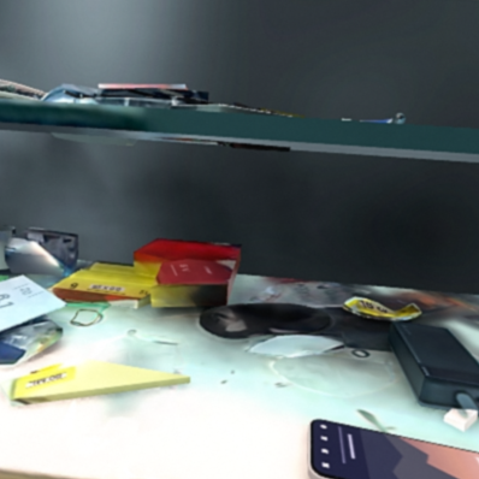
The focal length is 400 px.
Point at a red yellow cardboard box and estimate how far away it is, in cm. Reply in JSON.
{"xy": [203, 264], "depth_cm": 57.1}
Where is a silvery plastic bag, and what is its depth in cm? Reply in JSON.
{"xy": [27, 248], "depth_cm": 63.5}
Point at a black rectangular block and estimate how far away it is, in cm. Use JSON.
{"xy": [437, 374], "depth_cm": 36.8}
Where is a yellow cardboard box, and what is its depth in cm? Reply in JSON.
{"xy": [125, 282], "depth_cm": 58.1}
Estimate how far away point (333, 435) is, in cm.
31.2
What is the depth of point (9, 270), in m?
0.654
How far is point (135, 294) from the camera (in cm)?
55.0
